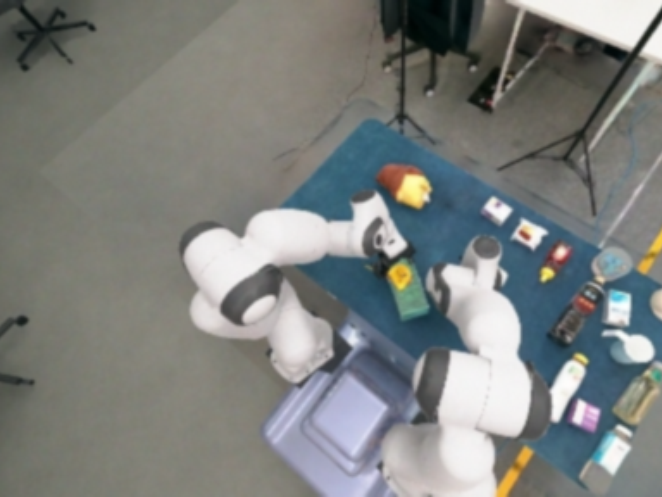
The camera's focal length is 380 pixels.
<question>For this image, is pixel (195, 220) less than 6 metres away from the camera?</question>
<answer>yes</answer>
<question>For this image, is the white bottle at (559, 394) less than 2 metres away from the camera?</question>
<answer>yes</answer>
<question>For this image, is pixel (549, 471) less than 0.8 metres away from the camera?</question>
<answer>no</answer>
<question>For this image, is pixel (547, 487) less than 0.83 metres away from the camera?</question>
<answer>no</answer>
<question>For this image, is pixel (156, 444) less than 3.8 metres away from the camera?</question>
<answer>yes</answer>
